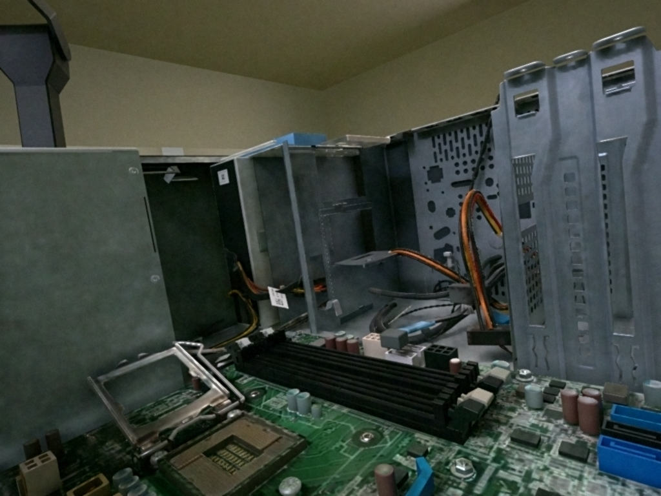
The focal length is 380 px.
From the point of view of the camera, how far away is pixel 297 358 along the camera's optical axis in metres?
0.227

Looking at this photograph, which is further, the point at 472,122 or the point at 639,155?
the point at 472,122

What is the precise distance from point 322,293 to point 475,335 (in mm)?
181

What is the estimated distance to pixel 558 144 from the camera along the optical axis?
0.579 ft

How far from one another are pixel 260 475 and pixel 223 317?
243 mm

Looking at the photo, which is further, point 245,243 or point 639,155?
point 245,243

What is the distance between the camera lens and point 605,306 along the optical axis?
6.89 inches

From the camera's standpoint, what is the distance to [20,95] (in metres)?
0.486

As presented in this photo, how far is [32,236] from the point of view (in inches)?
7.15

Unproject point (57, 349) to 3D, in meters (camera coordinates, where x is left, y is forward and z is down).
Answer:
(0.136, 0.187, 0.050)

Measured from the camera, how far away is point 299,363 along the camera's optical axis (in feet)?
0.705

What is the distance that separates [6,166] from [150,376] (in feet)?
0.423

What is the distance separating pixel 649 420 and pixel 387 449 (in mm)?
92

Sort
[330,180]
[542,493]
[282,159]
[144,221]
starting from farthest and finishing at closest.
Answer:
1. [330,180]
2. [282,159]
3. [144,221]
4. [542,493]

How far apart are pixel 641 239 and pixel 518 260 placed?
51 millimetres

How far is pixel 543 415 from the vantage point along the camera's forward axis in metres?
0.149

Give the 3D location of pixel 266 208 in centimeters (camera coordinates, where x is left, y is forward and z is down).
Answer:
(5.5, 32.8, -3.4)

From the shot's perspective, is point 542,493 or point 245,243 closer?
point 542,493

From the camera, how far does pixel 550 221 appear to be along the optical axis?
0.604ft

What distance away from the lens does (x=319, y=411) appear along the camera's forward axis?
170 millimetres

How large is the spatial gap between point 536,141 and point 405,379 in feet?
0.423

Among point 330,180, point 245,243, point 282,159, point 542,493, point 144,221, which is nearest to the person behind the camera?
point 542,493

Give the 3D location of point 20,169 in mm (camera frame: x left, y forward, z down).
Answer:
(147, 179, -37)
